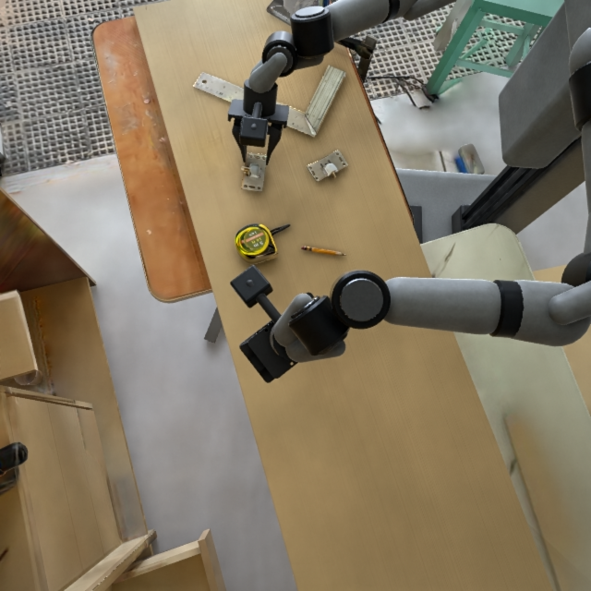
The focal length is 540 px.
Query: Q: distance between the yellow tape measure located at x=261, y=249 and point x=564, y=584, in cm?
Result: 74.8 centimeters.
Query: Depth reading at the metal plate located at x=250, y=174, in cm?
Result: 99.0 centimeters.
Query: Determine whether point x=498, y=584 is located at a distance greater than 56 centimeters from the camera.
Result: Yes.
Query: Is it the steel try square located at x=329, y=84 or point x=564, y=584 that's closer to the camera?
Result: Point x=564, y=584.
Query: depth of the yellow tape measure located at x=261, y=249
Give it in cm.
Result: 93.4 centimeters.
